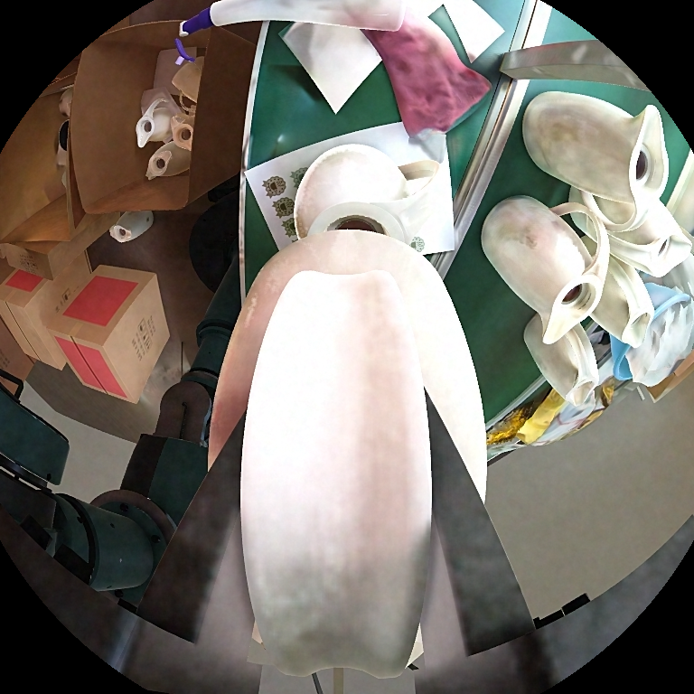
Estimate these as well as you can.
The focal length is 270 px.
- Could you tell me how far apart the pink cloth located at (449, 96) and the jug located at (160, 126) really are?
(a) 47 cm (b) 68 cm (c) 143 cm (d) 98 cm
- (d) 98 cm
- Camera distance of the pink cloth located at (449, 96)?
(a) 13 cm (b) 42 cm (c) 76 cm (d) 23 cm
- (d) 23 cm
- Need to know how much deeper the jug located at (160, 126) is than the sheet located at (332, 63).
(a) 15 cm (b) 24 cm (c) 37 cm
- (c) 37 cm
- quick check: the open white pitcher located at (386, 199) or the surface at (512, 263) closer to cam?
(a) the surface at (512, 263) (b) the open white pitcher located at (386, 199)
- (b) the open white pitcher located at (386, 199)
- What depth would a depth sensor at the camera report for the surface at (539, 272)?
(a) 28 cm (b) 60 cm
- (a) 28 cm
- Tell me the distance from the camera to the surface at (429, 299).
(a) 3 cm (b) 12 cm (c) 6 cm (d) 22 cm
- (b) 12 cm
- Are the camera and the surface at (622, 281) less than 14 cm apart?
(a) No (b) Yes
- (a) No
